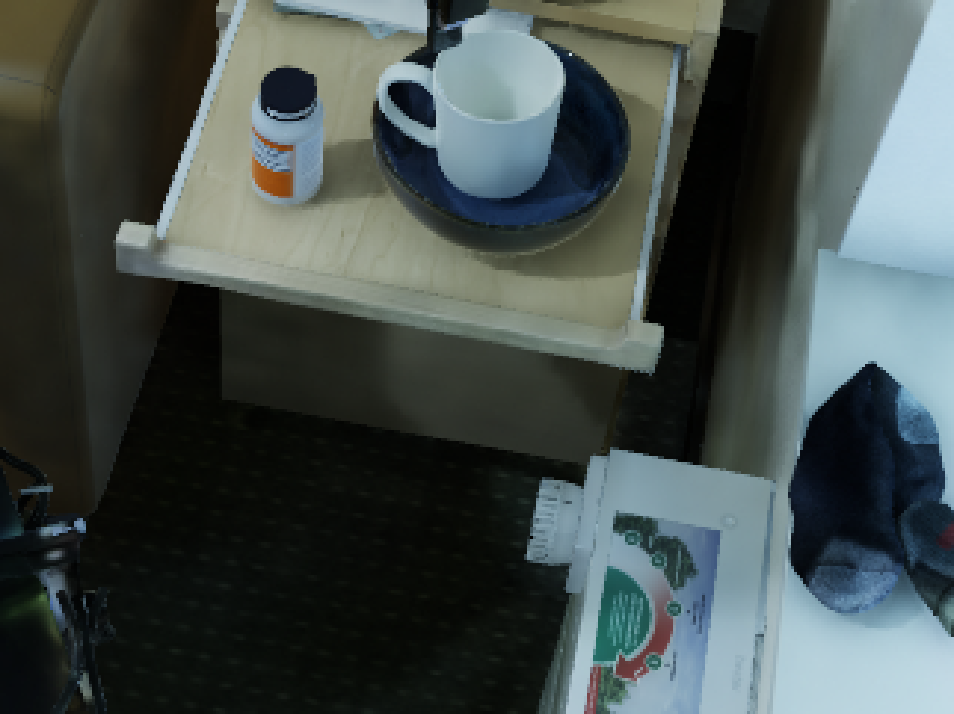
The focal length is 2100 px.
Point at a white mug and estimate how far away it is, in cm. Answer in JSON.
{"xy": [505, 155], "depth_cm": 147.5}
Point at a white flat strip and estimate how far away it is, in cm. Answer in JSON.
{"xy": [413, 16], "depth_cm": 162.8}
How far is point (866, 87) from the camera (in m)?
1.487
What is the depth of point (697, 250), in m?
2.427
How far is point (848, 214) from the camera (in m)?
1.444
